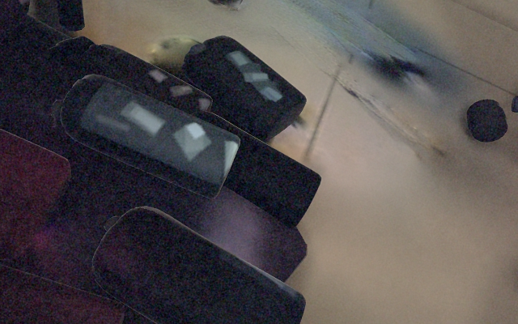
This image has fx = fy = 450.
In this picture, how far from the camera is the black rounded block at column 277, row 109?
A: 20.8 inches
B: 13.3 inches
C: 8.6 inches
D: 5.5 inches
A
What's the overall length of the black rounded block at column 277, row 109?
A: 9.6 inches
B: 6.1 inches
B
